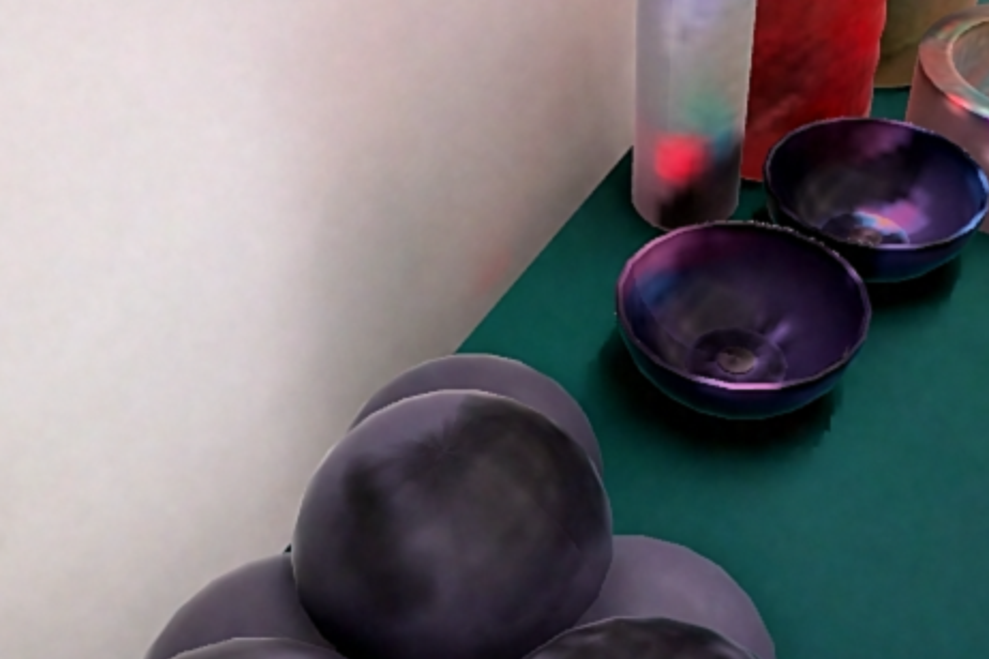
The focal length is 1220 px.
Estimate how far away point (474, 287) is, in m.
0.46
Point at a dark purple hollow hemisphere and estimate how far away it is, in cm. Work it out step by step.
Position in the image: (735, 281)
Endpoints: (617, 319), (869, 319)
Size in the image = 869 − 617 = 252 px
True size ≈ 7.7 cm
Distance from the camera = focal length × true size / size in the image = 1220 × 7.7 / 252 = 37.3 cm
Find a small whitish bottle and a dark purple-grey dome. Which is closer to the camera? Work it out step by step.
Small whitish bottle: at (677, 33), depth ≈ 39.1 cm
Dark purple-grey dome: at (446, 587), depth ≈ 26.4 cm
Depths: 26.4 < 39.1
Closer: dark purple-grey dome
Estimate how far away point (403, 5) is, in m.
0.36
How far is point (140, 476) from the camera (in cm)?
31.8
